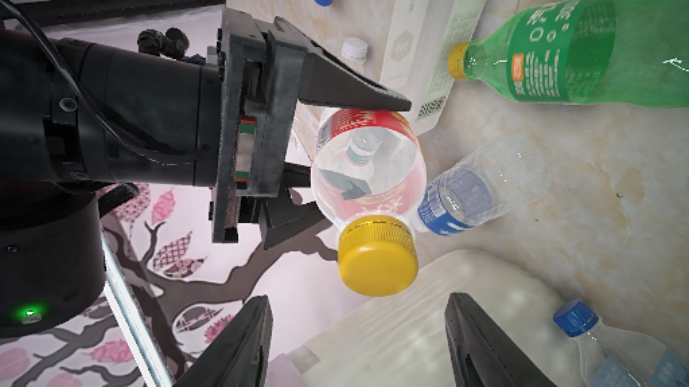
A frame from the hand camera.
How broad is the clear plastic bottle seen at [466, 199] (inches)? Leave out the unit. 2.4
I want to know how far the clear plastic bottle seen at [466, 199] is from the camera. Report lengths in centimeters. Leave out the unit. 26.9
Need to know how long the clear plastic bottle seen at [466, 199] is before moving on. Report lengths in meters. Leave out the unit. 0.129
